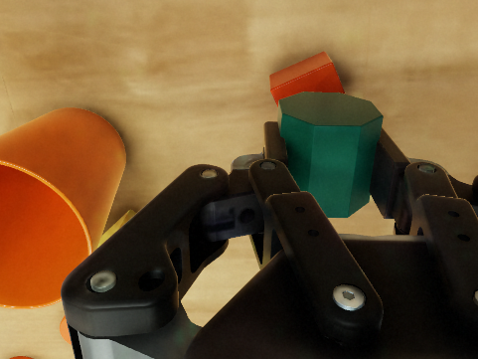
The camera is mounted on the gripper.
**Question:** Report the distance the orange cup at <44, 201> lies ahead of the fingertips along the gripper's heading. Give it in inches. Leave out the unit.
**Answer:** 1.5

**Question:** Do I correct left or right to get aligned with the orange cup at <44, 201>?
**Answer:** left

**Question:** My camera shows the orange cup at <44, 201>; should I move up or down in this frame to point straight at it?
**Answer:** down

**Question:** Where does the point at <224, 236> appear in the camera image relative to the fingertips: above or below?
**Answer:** below

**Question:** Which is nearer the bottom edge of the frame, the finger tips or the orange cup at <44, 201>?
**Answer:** the orange cup at <44, 201>

